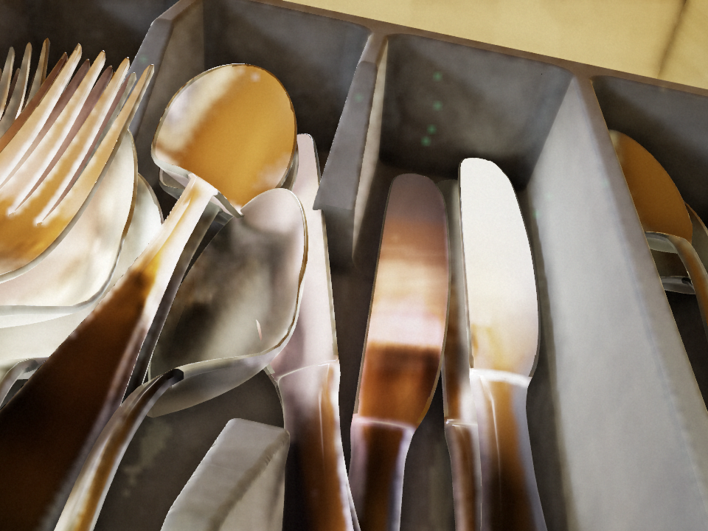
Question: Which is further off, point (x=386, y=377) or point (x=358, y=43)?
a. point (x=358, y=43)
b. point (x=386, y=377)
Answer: a.

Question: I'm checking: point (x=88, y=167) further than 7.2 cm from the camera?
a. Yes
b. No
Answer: a.

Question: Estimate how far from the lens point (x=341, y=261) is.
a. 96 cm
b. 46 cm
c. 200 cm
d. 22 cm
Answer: d.

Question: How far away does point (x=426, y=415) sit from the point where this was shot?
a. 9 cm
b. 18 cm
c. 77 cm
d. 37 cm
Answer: b.

